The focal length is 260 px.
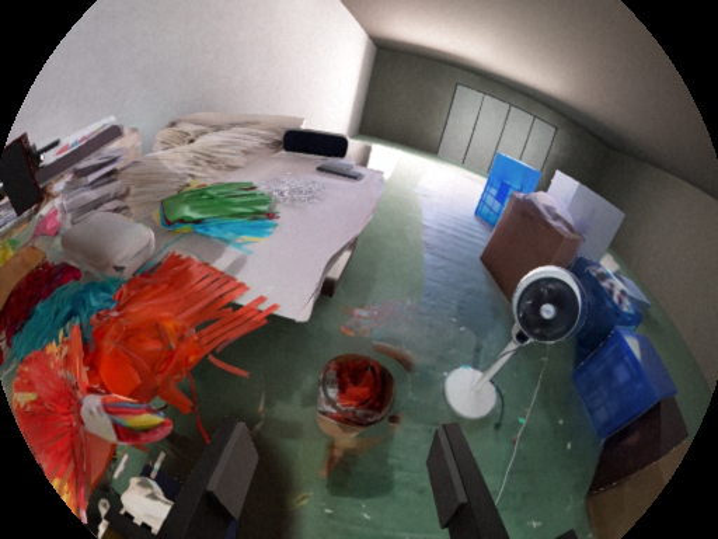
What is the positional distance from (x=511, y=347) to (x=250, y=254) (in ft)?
3.389

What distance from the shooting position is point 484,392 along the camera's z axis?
114.9cm

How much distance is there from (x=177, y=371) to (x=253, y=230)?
317 mm

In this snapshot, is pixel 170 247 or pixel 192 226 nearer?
pixel 170 247

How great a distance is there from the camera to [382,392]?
2.831 ft

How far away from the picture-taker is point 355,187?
792 mm

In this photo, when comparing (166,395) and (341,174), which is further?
(341,174)

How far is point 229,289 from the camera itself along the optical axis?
0.341 metres

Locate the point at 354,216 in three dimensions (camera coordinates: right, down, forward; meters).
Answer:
(-0.012, -0.127, 0.615)

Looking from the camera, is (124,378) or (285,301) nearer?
(124,378)

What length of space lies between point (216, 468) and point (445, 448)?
8.3 cm

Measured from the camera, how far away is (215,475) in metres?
0.059

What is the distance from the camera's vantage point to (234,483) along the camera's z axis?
0.066 meters

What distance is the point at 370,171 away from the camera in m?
0.983

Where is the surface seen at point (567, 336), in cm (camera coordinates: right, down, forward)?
(72.1, 23.1, 67.2)

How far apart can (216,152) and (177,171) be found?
0.711 feet

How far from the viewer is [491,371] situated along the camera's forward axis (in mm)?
1036

